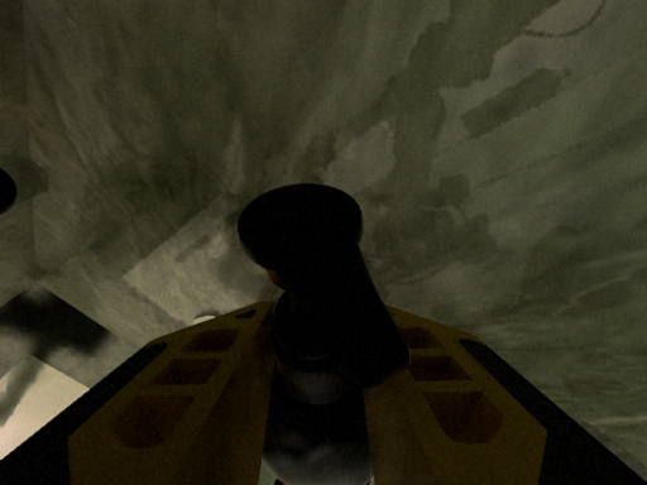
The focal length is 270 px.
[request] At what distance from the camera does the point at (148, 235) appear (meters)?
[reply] 0.519 meters
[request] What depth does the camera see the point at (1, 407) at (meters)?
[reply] 1.059 meters
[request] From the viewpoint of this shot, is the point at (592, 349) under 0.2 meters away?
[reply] nope
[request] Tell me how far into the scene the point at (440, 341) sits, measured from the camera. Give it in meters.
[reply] 0.063 meters
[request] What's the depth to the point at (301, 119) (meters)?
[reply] 0.251 meters
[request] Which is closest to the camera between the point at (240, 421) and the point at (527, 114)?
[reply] the point at (240, 421)
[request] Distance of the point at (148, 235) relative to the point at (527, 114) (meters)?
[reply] 0.594 meters
